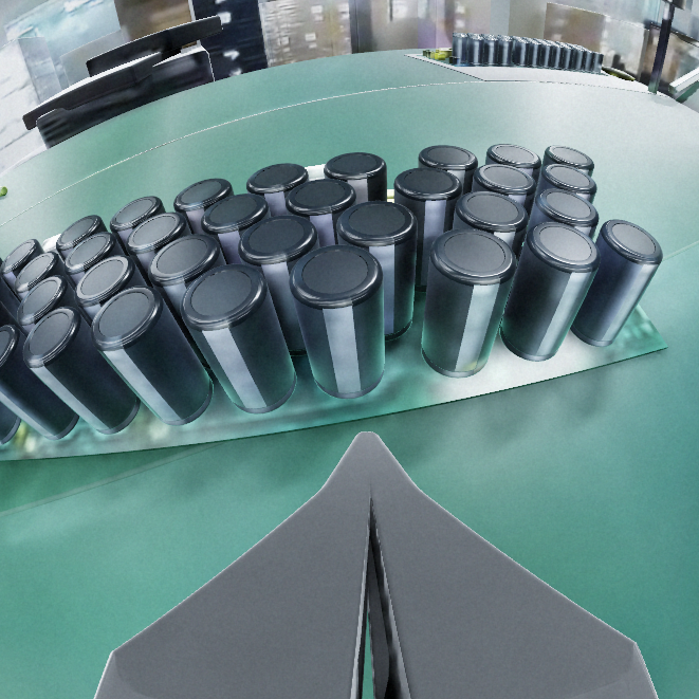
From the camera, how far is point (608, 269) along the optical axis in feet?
0.497

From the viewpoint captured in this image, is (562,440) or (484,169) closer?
(562,440)

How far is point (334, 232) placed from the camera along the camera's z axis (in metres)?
0.178

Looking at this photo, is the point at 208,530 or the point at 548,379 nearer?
the point at 208,530

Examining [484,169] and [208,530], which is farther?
[484,169]

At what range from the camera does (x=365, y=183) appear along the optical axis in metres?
0.190

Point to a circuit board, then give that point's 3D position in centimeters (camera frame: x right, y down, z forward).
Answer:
(236, 351), at (-4.2, 0.1, 14.0)

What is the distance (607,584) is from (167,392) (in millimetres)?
208

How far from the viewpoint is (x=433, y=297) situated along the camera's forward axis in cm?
15.4

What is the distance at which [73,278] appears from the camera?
167 millimetres

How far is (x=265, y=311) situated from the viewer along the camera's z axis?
14.1 centimetres

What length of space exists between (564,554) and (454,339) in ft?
0.345

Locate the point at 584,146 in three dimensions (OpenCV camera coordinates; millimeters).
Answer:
(287, -250, 367)

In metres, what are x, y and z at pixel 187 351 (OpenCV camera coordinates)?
(-0.072, 0.001, 0.162)

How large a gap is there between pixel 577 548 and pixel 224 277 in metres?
0.184

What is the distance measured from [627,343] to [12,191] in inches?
36.44

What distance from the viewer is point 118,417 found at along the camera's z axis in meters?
0.171

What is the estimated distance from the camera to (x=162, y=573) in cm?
13.5
